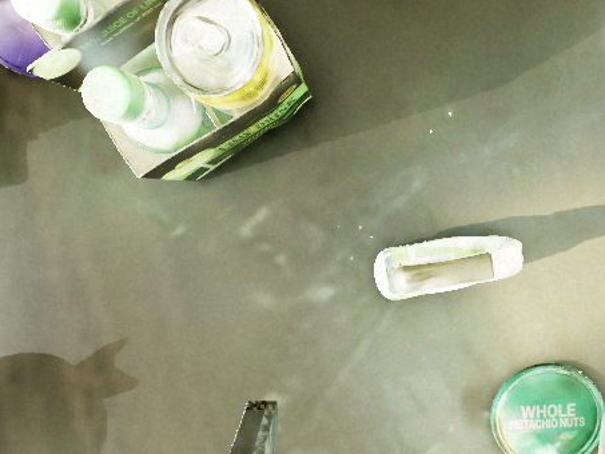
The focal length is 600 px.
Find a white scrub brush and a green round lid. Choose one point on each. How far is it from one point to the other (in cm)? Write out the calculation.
White scrub brush: pixel (448, 273), depth ≈ 39.2 cm
Green round lid: pixel (538, 418), depth ≈ 47.1 cm
Gap in the image plane ≈ 14.0 cm
Depth gap = 47.1 − 39.2 = 7.9 cm
Distance = √(gap in the image plane² + depth gap²) = √(14.0² + 7.9²) = 16.1 cm
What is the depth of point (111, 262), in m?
0.47
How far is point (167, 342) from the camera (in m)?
0.48
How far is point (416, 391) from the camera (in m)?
0.48
